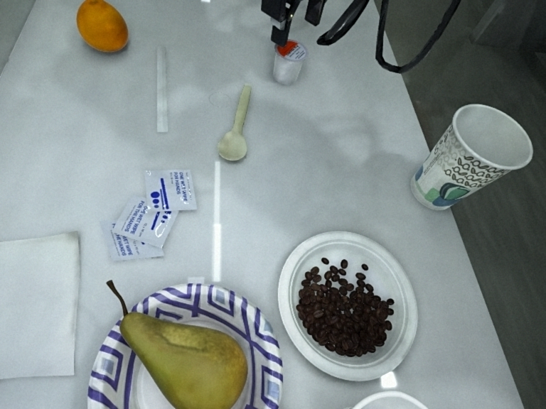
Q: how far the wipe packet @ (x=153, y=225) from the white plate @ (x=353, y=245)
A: approximately 22.3 cm
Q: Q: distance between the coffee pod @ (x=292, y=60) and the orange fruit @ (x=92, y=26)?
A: approximately 26.6 cm
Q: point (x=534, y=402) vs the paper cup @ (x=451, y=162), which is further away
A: point (x=534, y=402)
